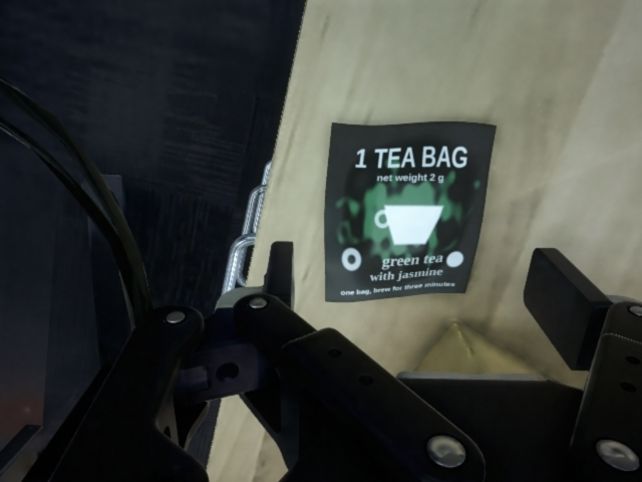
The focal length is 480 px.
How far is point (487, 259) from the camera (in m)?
0.20
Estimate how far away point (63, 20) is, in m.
0.97
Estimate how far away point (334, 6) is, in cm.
17.1
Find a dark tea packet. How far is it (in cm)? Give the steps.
Location: (423, 175)
Endpoints: (410, 123), (410, 296)
Size in pixels = 296 - 123 = 173 px
True size ≈ 7.2 cm
Distance from the camera = focal length · true size / size in pixels = 480 · 7.2 / 173 = 20.0 cm
